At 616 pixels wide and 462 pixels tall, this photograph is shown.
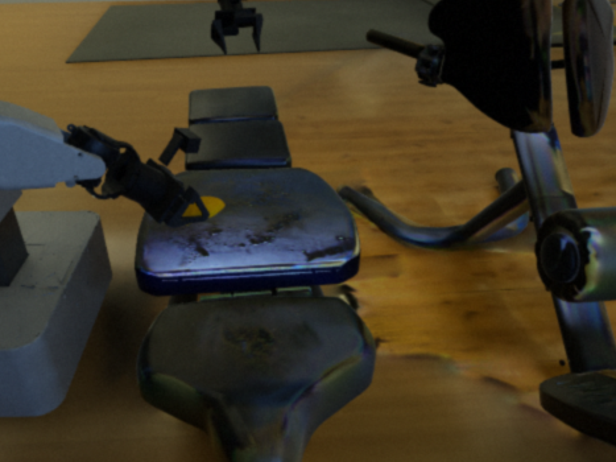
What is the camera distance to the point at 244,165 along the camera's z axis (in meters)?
1.16

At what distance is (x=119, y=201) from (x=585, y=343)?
1.50 m

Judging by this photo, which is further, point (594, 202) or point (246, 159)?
point (594, 202)

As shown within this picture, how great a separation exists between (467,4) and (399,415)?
935mm

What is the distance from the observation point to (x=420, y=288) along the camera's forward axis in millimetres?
1514

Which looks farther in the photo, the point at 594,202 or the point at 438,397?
the point at 594,202

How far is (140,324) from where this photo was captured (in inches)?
53.31

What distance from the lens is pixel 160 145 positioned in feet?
7.50

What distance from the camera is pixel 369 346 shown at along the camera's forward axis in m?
0.72

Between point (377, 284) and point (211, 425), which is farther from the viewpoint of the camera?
point (377, 284)

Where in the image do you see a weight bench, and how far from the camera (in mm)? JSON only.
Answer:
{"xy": [276, 364], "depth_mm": 666}

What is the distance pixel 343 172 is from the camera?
6.916 ft

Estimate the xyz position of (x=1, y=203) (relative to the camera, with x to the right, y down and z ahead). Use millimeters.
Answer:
(-622, -55, 1033)

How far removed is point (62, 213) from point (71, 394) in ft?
1.52

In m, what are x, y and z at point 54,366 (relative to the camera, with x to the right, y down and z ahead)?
(-0.508, 0.271, 1.031)

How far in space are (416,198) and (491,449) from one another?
1.01 m

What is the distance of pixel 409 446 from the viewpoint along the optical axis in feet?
3.58

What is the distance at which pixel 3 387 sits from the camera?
0.99 m
